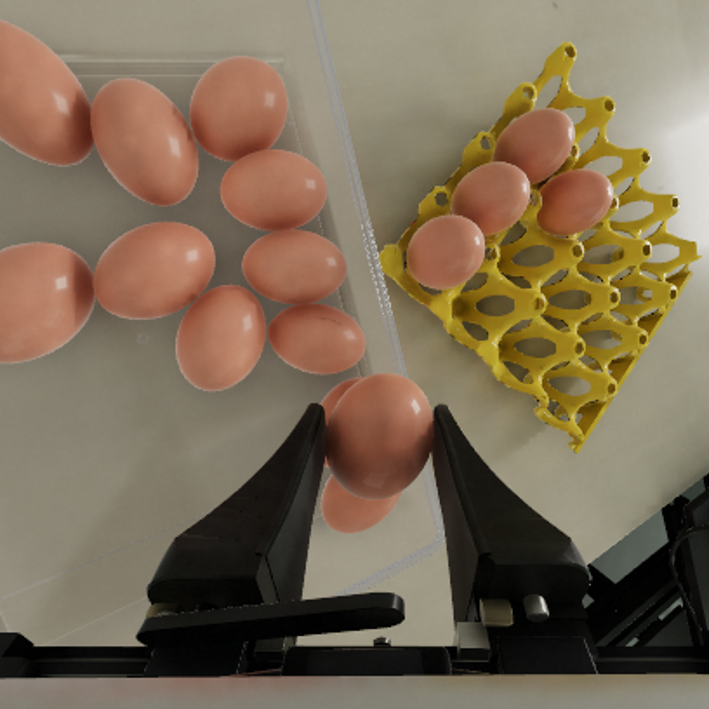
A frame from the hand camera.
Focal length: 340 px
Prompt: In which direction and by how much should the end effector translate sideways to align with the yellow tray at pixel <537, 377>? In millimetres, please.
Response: right by 113

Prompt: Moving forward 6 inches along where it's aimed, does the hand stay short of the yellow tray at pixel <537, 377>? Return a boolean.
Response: false

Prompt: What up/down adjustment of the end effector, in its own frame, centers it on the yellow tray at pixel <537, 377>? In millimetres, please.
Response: down by 49

